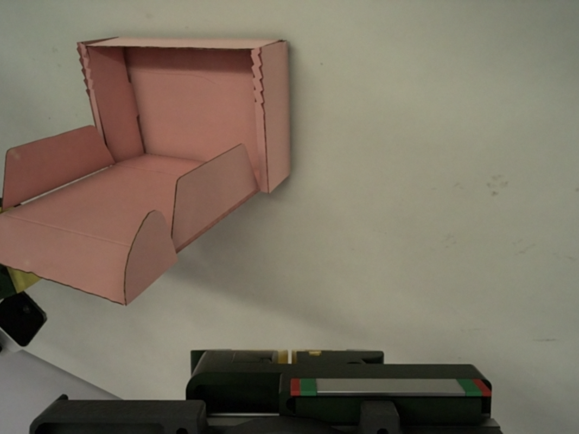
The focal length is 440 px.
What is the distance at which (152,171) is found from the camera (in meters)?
0.353

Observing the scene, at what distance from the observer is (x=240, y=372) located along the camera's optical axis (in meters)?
0.104

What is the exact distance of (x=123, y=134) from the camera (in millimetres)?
374

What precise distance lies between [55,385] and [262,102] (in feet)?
2.082

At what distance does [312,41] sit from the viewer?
296 millimetres

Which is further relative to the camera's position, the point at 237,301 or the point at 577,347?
the point at 237,301

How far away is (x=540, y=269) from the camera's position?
29.8cm

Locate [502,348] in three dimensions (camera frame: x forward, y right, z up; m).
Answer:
(0.337, 0.163, -0.101)

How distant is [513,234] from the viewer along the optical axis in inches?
11.63

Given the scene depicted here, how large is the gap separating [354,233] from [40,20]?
0.329m

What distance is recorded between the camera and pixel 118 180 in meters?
0.337

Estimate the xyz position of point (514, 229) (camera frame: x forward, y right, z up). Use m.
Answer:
(0.294, 0.151, -0.008)

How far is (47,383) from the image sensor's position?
695 mm

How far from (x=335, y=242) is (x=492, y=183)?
12.7cm

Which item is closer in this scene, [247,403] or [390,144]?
[247,403]

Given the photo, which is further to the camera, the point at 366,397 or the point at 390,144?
the point at 390,144

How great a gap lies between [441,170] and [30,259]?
25.5 cm
